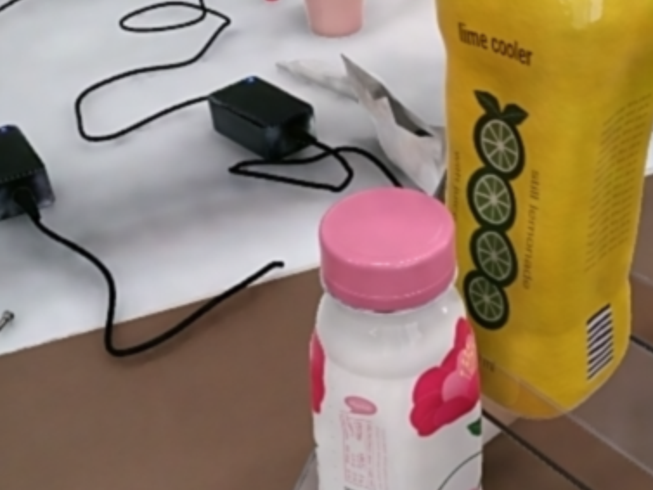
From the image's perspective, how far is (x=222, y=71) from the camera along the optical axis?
0.819 meters

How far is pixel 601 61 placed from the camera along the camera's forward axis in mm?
227

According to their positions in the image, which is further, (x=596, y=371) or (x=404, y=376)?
(x=596, y=371)

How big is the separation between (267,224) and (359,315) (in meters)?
0.370

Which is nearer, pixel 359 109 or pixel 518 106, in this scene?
pixel 518 106

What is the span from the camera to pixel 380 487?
0.276 meters

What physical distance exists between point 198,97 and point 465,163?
507 mm

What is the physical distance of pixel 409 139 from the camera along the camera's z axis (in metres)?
0.605

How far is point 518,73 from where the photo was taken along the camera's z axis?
24.1cm

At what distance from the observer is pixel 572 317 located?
28.7 cm

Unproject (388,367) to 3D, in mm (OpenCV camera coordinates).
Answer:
(18, 36, 251)

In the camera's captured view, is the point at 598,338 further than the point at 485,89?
Yes

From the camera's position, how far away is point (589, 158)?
24.9 centimetres

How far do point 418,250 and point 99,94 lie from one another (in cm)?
62.7

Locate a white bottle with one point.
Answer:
(406, 487)

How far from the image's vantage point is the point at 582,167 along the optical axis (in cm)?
24.9

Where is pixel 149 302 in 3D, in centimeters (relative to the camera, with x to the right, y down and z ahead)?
(-11.3, 3.7, 55.7)

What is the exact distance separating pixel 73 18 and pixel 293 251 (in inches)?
20.26
